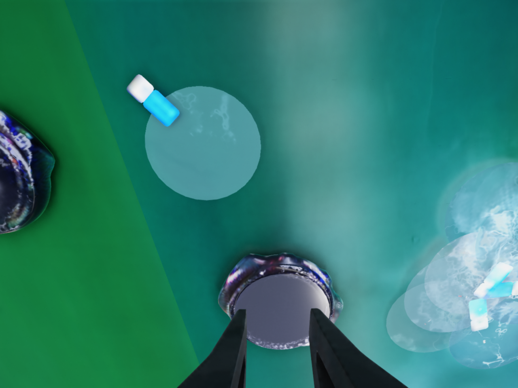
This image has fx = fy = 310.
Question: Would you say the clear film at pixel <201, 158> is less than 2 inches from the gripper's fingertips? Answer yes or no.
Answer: no

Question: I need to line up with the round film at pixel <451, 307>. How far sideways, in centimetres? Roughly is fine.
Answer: Something like 8 centimetres to the right.

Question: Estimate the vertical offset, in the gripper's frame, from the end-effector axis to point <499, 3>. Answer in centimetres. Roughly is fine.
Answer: Move the gripper 11 centimetres up.

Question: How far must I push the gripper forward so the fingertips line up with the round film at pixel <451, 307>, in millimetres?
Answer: Looks like 24 millimetres.

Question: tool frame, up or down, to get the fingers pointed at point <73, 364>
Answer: Go down.

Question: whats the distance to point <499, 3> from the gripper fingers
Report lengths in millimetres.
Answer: Approximately 134 millimetres.

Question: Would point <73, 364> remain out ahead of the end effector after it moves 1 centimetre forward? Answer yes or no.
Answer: yes

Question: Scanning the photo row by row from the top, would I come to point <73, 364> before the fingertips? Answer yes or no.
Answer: No.

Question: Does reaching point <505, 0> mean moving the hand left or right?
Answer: right

